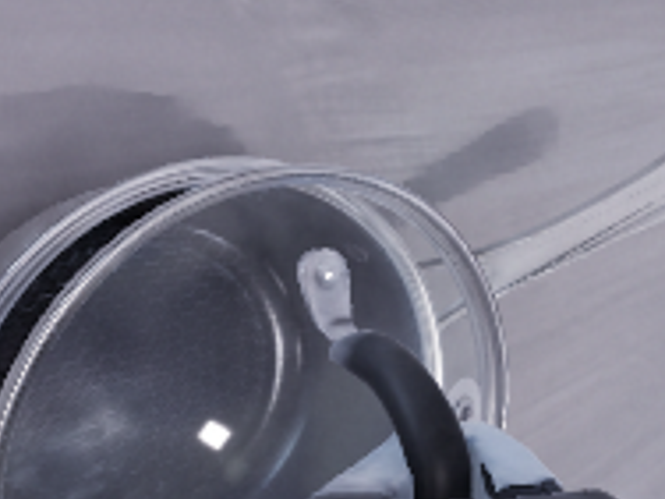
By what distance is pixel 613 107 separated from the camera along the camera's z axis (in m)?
0.46

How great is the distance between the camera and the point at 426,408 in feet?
0.51

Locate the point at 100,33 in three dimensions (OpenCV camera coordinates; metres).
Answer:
(-0.079, -0.078, 0.297)

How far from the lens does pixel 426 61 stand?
0.38 m

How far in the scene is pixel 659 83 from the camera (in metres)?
0.49

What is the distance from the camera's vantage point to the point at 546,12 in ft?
1.39

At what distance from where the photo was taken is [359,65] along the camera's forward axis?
35.6cm

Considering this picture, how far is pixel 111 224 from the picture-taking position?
0.30m

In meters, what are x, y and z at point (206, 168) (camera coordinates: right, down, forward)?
(-0.033, -0.024, 0.231)

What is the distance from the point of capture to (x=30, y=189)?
0.29 meters

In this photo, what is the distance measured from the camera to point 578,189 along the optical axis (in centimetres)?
44.5

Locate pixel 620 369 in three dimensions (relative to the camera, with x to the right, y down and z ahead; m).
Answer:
(0.189, 0.078, 0.476)
